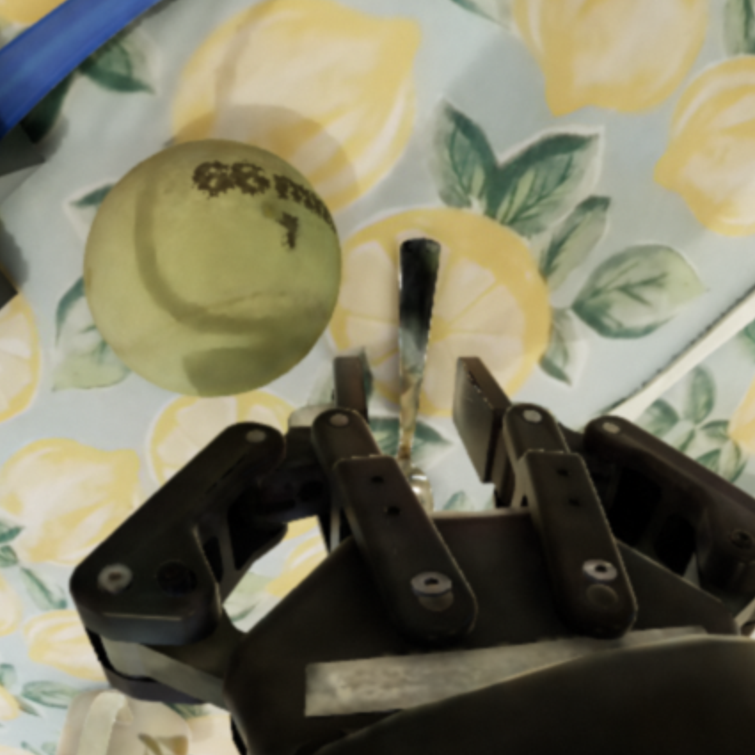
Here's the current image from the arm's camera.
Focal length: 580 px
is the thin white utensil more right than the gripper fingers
yes

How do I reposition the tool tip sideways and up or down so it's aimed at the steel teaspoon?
right by 0.007 m, then up by 0.017 m

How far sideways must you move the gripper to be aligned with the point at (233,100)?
left by 0.050 m

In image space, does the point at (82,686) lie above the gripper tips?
no

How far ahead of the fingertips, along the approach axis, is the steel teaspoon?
0.021 m

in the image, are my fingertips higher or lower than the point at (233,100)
lower

